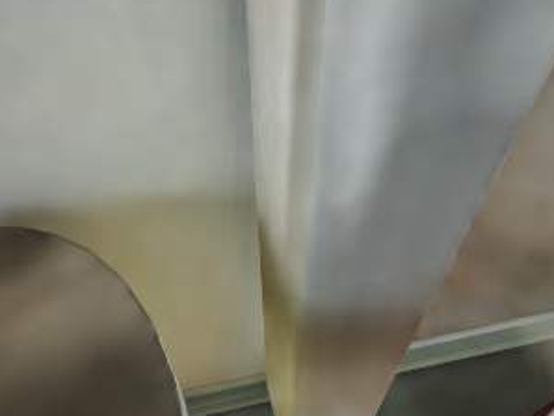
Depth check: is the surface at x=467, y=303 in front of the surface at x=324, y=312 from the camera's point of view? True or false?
False

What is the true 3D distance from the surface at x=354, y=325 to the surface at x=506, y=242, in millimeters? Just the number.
106

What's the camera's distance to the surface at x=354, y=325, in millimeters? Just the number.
77

